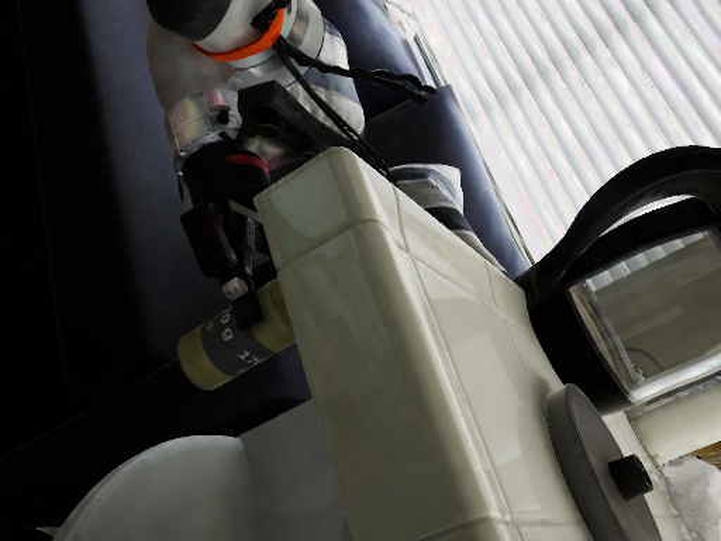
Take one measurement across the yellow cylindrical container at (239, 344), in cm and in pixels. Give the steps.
Physical size ≈ 5.2 cm
Endpoints: (221, 312), (252, 366)
Apparent size = sqrt((252 - 221)^2 + (366 - 312)^2) = 62 px
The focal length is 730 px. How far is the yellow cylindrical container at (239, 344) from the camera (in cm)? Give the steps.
Depth = focal length * physical size / apparent size = 730 * 5.2 / 62 = 61.2 cm
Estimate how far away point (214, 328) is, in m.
0.617
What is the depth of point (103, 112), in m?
1.164
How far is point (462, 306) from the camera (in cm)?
46.3
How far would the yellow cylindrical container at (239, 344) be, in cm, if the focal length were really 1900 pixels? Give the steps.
Depth = focal length * physical size / apparent size = 1900 * 5.2 / 62 = 159.4 cm
